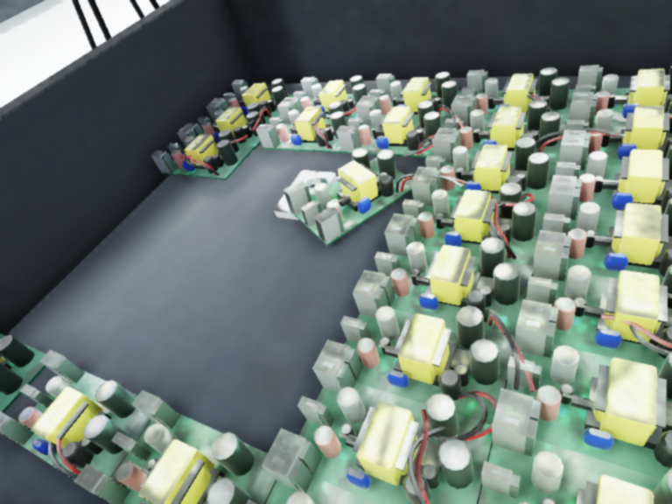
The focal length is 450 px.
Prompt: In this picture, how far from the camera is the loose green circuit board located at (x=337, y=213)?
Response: about 199 mm

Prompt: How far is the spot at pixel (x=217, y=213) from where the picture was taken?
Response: about 250 mm

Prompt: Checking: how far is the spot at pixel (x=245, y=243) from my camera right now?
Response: about 225 mm

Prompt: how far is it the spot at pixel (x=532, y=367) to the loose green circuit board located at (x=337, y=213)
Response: about 102 mm

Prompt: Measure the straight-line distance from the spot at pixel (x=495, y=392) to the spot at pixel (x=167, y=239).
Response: about 183 mm

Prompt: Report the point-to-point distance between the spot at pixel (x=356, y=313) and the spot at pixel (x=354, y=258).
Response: about 30 mm

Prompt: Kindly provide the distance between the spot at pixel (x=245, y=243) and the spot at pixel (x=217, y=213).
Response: about 37 mm

